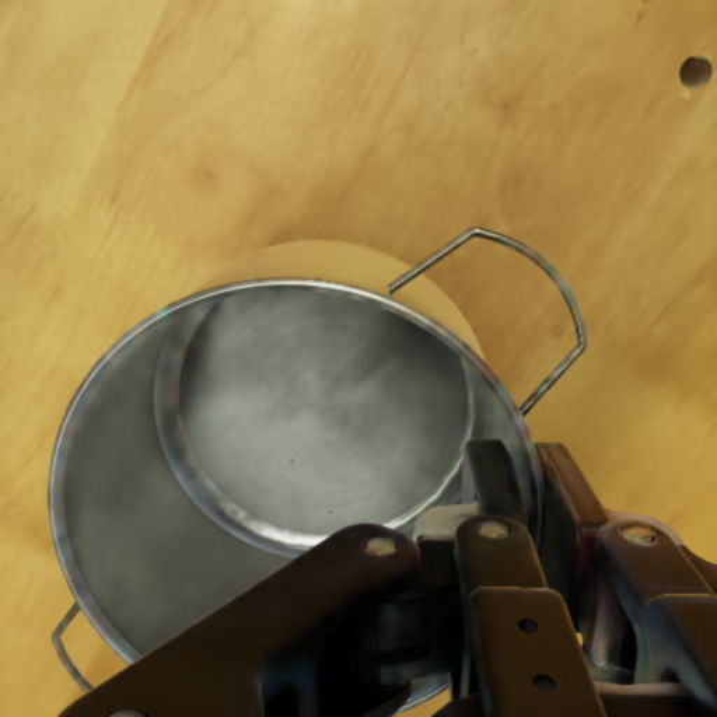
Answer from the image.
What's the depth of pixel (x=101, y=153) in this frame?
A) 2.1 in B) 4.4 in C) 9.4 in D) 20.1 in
C
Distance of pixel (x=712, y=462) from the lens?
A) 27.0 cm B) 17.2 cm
A
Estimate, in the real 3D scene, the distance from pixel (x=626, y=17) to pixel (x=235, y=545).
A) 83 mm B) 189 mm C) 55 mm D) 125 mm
B
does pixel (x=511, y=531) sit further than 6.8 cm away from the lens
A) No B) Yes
B
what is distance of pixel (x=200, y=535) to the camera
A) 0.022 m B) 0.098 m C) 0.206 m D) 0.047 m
C
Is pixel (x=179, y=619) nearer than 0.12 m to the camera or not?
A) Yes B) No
B
